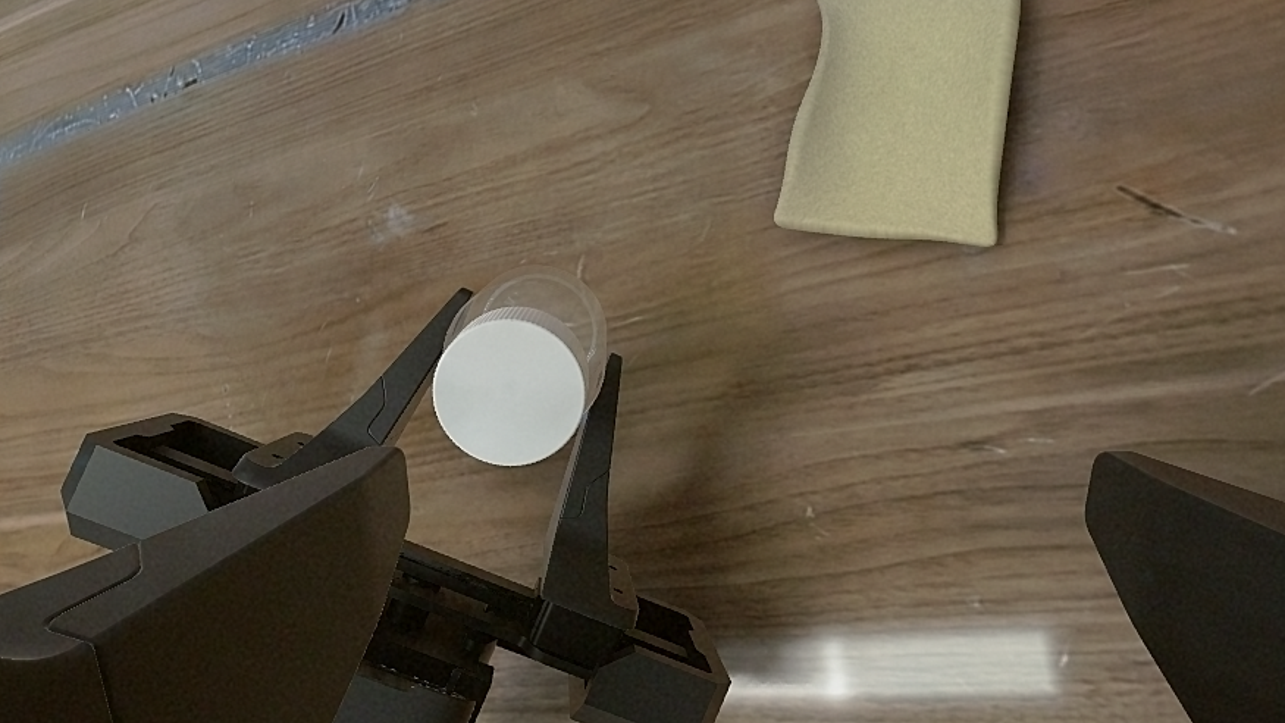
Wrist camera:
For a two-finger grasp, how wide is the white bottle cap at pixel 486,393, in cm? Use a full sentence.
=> Width-wise, the white bottle cap at pixel 486,393 comes in at 3.7 centimetres.
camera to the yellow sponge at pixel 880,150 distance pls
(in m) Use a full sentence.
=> Seen from the camera, the yellow sponge at pixel 880,150 lies at a depth of 0.320 metres.
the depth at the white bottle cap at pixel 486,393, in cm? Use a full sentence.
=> The distance between the lens and the white bottle cap at pixel 486,393 is 20.9 centimetres.
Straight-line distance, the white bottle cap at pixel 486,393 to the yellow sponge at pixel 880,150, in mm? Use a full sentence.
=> As the crow flies, the white bottle cap at pixel 486,393 to the yellow sponge at pixel 880,150 is 184 millimetres.
